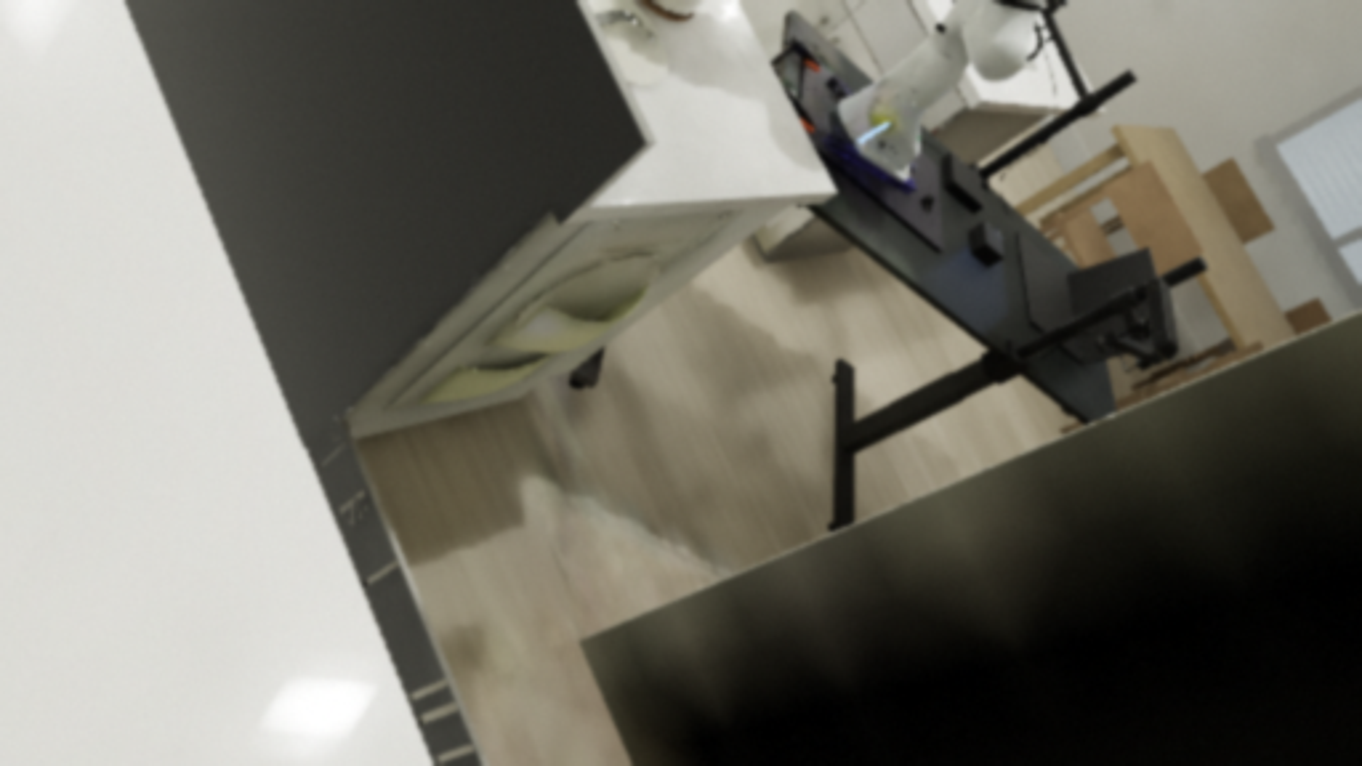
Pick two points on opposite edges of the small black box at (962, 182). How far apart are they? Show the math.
True size ~ 14.0 cm
Edge pixels: (941, 164), (984, 202)
Size in the image = sqrt((984 - 941)**2 + (202 - 164)**2) = 57 px
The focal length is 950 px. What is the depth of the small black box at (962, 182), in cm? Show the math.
Distance from the camera = focal length * true size / size in the image = 950 * 14.0 / 57 = 233.3 cm
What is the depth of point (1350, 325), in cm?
73.2
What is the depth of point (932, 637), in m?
1.025
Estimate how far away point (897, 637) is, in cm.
105.4
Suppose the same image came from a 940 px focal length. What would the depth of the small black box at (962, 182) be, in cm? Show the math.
Distance from the camera = focal length * true size / size in the image = 940 * 14.0 / 57 = 230.9 cm
